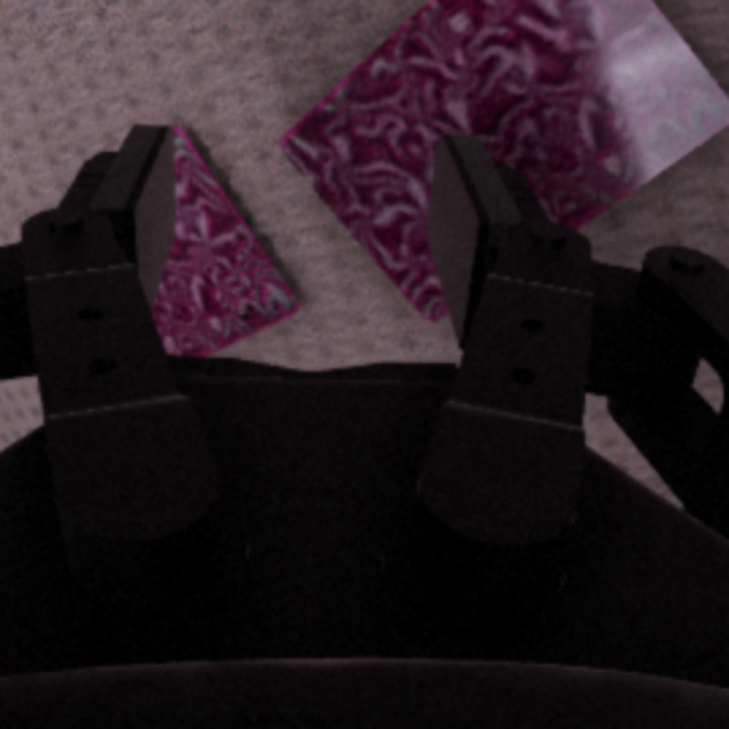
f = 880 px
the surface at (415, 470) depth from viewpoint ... 78 millimetres
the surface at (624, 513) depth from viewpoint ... 75 millimetres
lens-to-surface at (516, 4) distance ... 160 millimetres
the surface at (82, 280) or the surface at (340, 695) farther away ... the surface at (82, 280)
